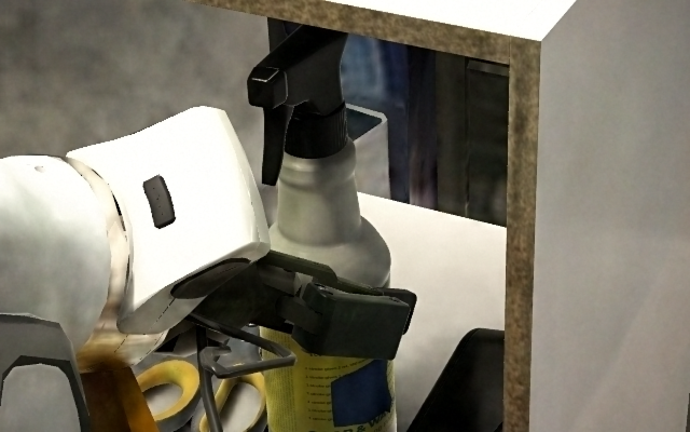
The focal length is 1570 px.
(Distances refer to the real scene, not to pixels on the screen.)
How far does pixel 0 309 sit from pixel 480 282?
45.7 centimetres

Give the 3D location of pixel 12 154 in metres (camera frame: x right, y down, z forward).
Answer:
(-0.171, -0.031, 0.806)

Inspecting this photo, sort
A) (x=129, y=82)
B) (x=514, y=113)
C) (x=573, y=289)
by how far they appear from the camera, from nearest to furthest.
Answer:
1. (x=514, y=113)
2. (x=573, y=289)
3. (x=129, y=82)

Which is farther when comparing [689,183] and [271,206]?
[271,206]

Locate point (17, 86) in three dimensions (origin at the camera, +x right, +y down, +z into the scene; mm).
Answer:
(-166, -66, 797)

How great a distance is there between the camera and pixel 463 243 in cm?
100.1

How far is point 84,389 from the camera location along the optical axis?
665 millimetres

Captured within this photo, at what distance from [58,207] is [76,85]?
0.26m

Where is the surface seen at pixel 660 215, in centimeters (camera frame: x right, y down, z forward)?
(16.6, 0.0, 82.7)

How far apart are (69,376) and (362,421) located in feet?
0.87

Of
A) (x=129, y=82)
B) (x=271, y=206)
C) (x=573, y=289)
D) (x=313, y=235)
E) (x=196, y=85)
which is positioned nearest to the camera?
(x=573, y=289)

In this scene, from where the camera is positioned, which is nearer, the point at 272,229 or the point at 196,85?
the point at 272,229

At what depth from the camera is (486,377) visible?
0.80m

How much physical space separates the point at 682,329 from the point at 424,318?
0.518 ft

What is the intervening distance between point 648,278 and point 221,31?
0.31 meters

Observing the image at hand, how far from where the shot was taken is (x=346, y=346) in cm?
69.5

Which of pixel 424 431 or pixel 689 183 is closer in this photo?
pixel 424 431

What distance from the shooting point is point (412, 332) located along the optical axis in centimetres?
92.6

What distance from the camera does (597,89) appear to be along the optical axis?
0.67 metres

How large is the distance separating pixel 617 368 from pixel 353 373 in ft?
0.47

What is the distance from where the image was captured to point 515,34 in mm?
591

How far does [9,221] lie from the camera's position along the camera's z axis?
56.1 cm

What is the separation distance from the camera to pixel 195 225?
605mm
